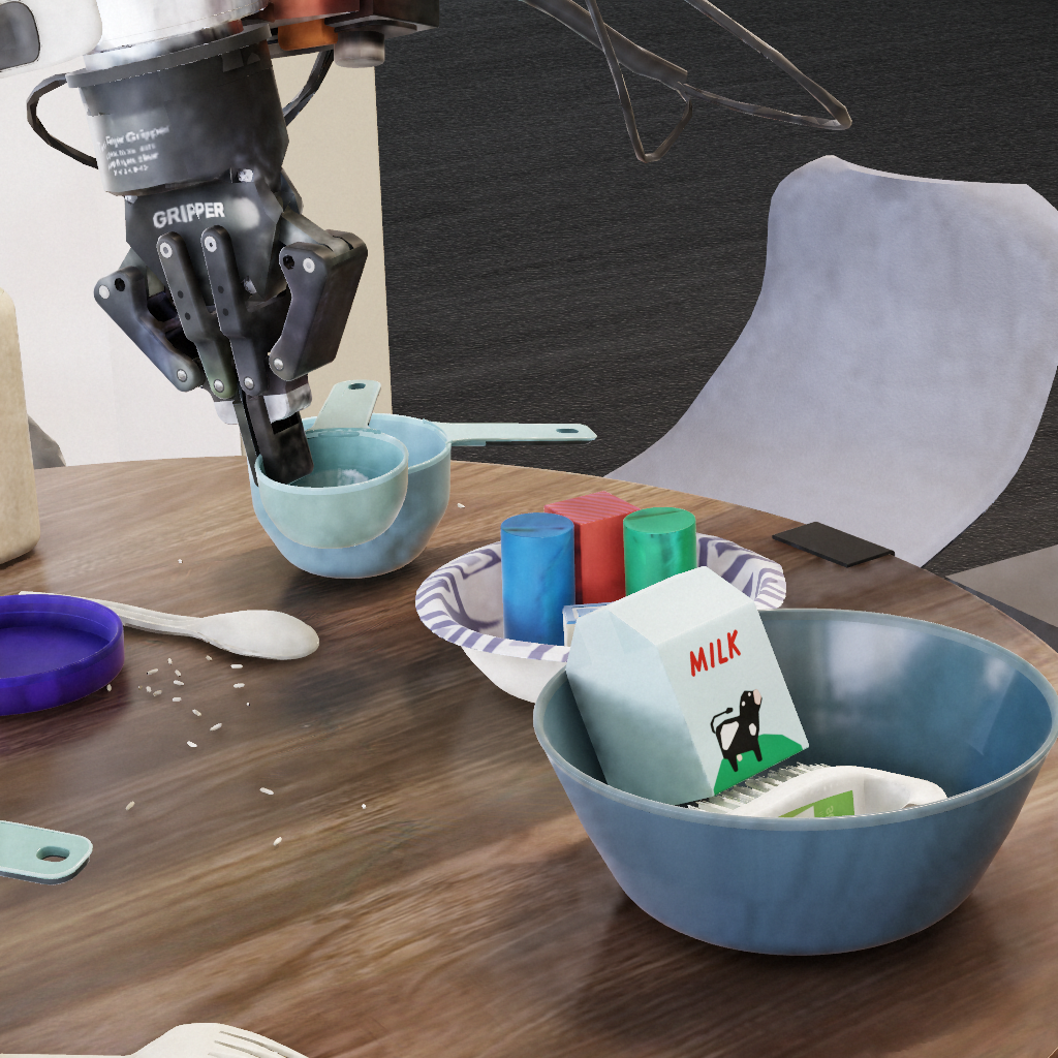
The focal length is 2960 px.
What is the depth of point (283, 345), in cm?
114.4
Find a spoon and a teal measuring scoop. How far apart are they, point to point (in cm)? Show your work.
Spoon: at (236, 638), depth ≈ 122.8 cm
Teal measuring scoop: at (345, 514), depth ≈ 114.7 cm
Gap in the image plane ≈ 7.2 cm
Depth gap = 122.8 - 114.7 = 8.1 cm
Total distance = √(gap in the image plane² + depth gap²) = √(7.2² + 8.1²) = 10.8 cm
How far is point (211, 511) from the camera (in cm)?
139.8
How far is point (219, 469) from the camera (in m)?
1.456
